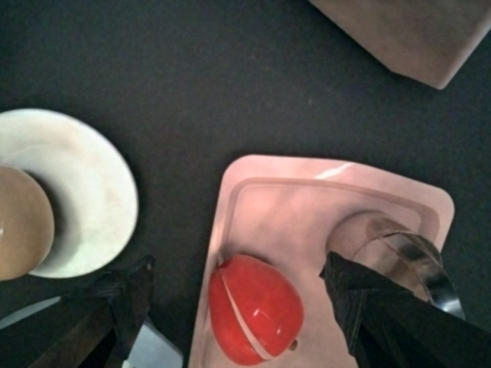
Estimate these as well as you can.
what's the in-plane offset to point (468, 41) from the tool tip's line
Use inches. Reply in plain English. The offset is 3.3 inches right and 2.8 inches up.
In the eye-in-hand camera, how far vertically is the red toy fruit seen at (253, 279) from the gripper's approach line? Use inches. Reply in plain English. Move 1.7 inches down.
Report the distance the red toy fruit seen at (253, 279) lies ahead of the fingertips along the gripper's heading. Use inches. Reply in plain English. 1.3 inches ahead.
